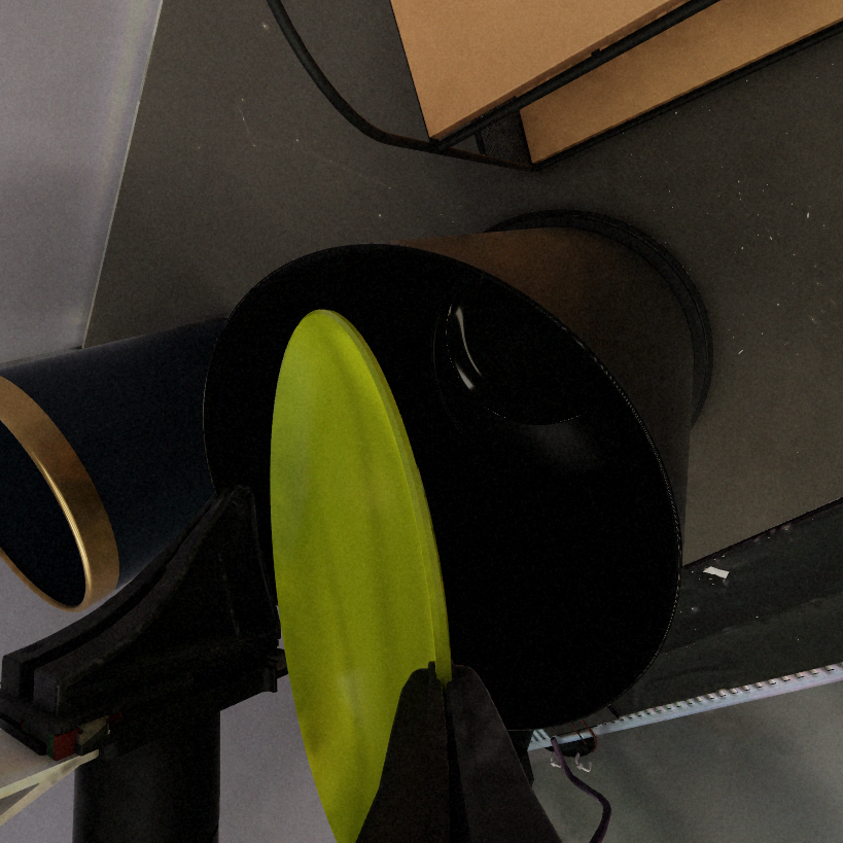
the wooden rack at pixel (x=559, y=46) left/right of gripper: right
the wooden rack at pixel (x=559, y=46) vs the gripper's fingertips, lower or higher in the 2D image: higher
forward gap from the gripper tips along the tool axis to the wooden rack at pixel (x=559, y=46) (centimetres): 12.3
